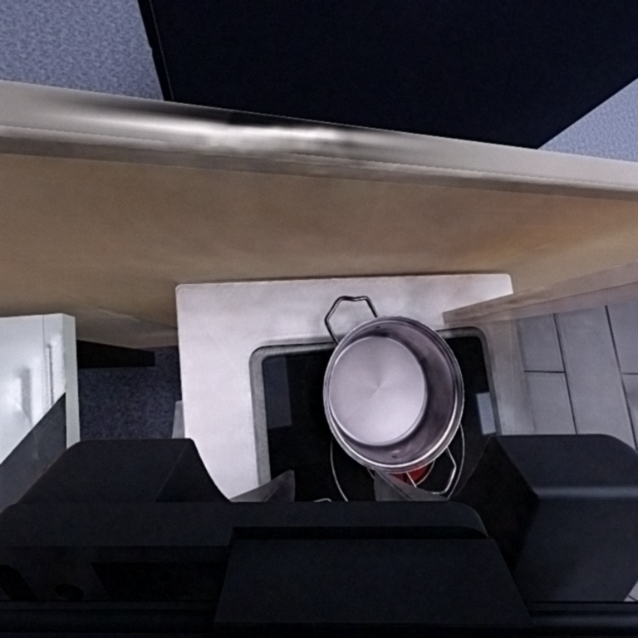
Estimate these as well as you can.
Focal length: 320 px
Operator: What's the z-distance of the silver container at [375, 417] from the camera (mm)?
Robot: 227 mm.
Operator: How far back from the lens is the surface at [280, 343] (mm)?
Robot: 223 mm.
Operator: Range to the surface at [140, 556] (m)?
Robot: 0.035 m.
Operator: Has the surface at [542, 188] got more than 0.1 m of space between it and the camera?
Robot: Yes.
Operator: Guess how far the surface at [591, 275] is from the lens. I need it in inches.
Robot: 5.9 in.
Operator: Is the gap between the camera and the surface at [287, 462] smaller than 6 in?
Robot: No.
